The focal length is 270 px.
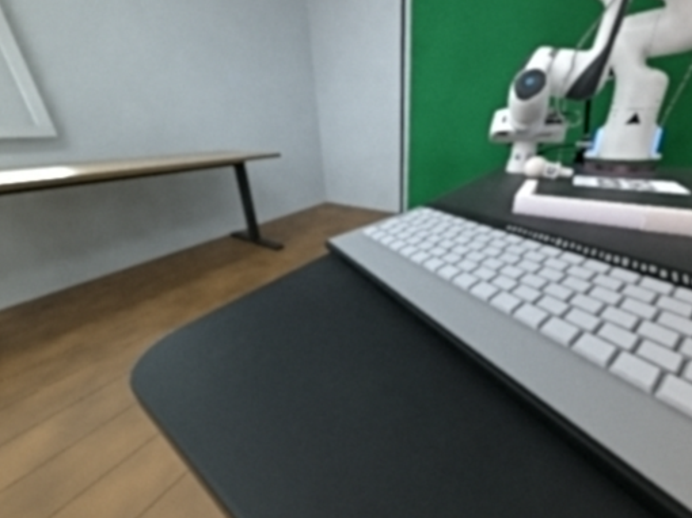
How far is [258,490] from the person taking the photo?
134mm

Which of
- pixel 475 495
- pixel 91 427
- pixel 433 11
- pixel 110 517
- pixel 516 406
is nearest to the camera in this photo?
pixel 475 495

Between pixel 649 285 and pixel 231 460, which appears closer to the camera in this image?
pixel 231 460

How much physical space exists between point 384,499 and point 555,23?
170.9 centimetres

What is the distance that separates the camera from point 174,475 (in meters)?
0.88

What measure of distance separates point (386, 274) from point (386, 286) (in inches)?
0.70

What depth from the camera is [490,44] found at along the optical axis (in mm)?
1154

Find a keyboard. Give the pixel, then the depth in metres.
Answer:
(639, 334), 0.144 metres

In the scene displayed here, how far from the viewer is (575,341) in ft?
0.51

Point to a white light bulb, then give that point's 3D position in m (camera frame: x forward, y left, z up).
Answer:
[535, 167], at (0.642, -0.535, 0.258)

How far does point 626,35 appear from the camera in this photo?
0.57 metres

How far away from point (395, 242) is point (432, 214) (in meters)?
0.09

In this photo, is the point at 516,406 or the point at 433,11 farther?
the point at 433,11

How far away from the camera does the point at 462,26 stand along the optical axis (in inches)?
47.14

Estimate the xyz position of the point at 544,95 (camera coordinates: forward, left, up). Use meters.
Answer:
(0.511, -0.462, 0.378)

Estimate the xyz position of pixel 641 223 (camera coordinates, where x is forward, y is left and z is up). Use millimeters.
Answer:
(320, -432, 53)

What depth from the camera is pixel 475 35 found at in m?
1.18

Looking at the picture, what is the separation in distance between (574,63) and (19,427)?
1.93 metres

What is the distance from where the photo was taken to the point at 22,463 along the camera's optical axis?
98.3 cm
